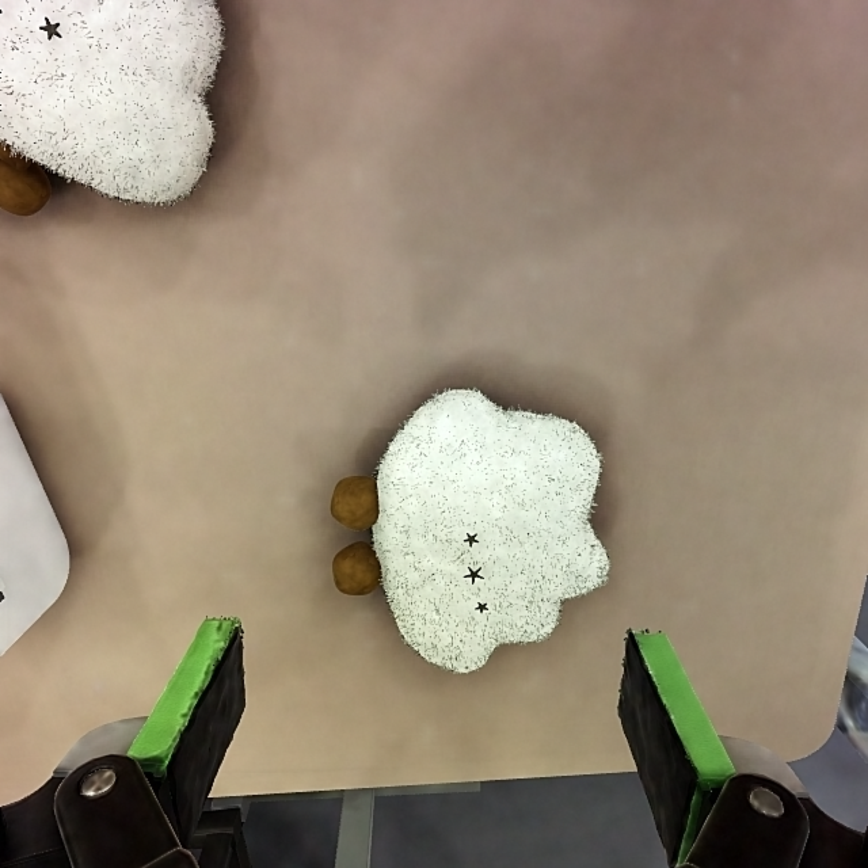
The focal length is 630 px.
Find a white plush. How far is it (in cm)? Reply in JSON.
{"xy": [456, 594], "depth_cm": 21.1}
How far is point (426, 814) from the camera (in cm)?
148.7
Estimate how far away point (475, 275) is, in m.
0.209
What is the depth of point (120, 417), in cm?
22.2
